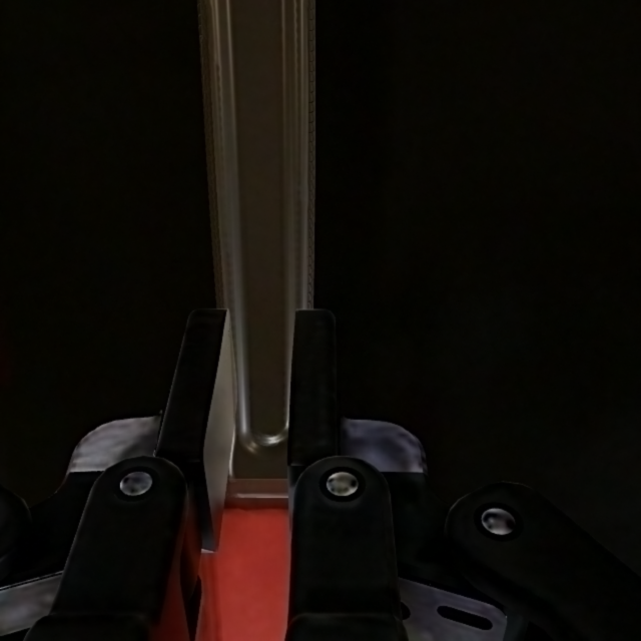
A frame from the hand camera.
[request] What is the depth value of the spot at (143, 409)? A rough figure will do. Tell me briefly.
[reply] Estimated at 19 centimetres.
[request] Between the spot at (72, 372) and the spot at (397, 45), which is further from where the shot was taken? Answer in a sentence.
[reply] The spot at (72, 372) is farther.
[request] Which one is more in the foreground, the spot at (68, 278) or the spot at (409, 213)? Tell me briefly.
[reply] The spot at (409, 213), I think.
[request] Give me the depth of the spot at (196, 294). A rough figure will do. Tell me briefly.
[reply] Close to 18 centimetres.
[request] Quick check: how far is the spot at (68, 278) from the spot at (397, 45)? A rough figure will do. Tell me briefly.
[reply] Roughly 10 centimetres in a straight line.
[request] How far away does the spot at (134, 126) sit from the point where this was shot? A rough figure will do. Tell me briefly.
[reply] About 17 centimetres.
